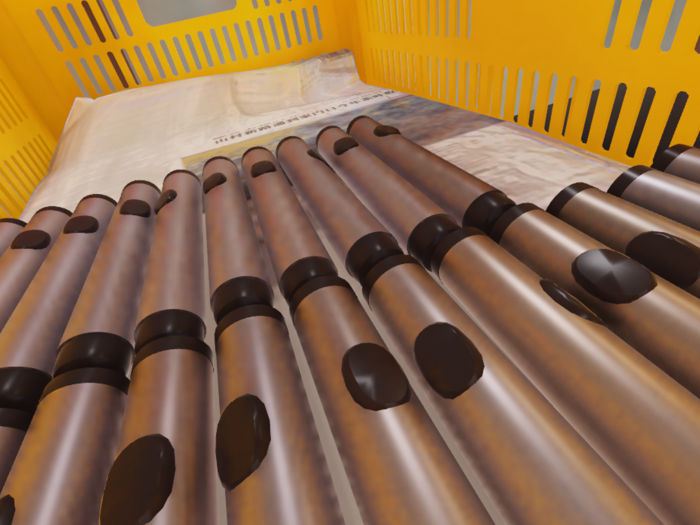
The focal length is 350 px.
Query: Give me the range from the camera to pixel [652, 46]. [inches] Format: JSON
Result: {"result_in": 6.3}
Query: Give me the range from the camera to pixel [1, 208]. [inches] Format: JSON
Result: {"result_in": 9.8}
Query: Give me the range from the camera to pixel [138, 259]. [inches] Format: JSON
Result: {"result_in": 6.0}
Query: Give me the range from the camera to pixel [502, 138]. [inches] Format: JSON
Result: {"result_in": 8.9}
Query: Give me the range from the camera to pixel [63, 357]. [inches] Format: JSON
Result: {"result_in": 4.2}
